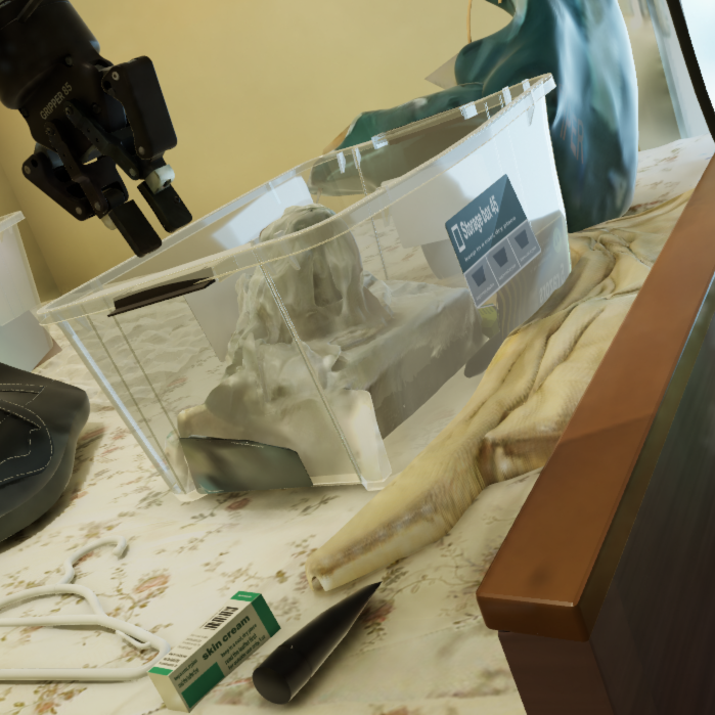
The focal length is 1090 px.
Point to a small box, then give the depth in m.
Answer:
(195, 664), 0.789 m

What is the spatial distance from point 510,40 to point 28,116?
2.774 ft

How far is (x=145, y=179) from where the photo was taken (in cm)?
71.0

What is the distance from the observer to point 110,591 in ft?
3.361

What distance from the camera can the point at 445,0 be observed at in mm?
2201

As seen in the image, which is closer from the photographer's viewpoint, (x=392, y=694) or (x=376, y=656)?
(x=392, y=694)

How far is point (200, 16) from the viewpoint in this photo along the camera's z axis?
2.446m

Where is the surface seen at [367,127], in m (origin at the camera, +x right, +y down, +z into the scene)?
(0.014, -0.311, 1.481)

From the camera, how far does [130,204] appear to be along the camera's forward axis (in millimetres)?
747

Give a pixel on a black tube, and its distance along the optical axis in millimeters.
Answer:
[272, 672], 733 millimeters

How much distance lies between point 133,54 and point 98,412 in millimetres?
1236

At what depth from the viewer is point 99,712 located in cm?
82.8

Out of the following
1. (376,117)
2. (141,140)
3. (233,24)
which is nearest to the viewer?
(141,140)

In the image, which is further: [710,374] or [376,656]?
[710,374]

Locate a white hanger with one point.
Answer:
[122,626]

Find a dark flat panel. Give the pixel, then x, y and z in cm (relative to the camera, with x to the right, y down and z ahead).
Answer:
[218, 462], at (-13.8, 10.4, 108.3)

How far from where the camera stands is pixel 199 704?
78.0 centimetres

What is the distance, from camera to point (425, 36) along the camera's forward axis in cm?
225.0

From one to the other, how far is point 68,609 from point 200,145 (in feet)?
5.700

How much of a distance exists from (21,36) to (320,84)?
69.27 inches

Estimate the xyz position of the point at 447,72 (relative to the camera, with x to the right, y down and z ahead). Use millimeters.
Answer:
(136, -431, 1656)
